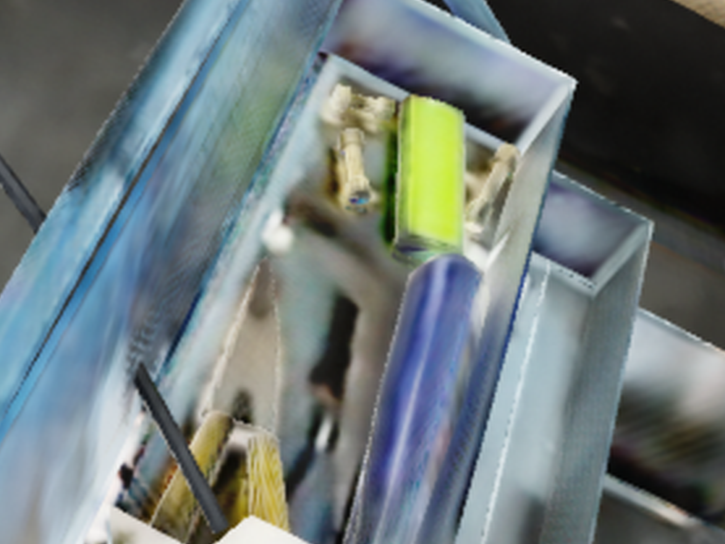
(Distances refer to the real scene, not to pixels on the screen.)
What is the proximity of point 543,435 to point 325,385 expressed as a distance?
0.128 metres

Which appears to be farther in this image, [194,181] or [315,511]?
[315,511]

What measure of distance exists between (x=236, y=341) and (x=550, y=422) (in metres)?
0.168

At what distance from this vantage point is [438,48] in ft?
1.871

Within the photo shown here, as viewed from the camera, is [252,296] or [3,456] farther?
[252,296]

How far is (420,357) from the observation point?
47.8 cm

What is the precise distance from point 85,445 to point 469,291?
174 millimetres

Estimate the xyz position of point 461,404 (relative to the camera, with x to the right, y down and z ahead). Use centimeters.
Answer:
(3.4, 4.5, 48.2)

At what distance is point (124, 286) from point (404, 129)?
0.230m

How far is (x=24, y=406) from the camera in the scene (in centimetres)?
29.6

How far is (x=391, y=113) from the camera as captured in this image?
0.568 metres

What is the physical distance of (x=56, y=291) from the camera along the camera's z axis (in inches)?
13.47

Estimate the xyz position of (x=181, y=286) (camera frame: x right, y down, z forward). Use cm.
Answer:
(-5.3, 0.4, 42.1)

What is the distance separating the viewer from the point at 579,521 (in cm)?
51.8

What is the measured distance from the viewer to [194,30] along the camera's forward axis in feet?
1.307

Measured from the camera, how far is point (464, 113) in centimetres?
59.1

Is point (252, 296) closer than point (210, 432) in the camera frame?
No
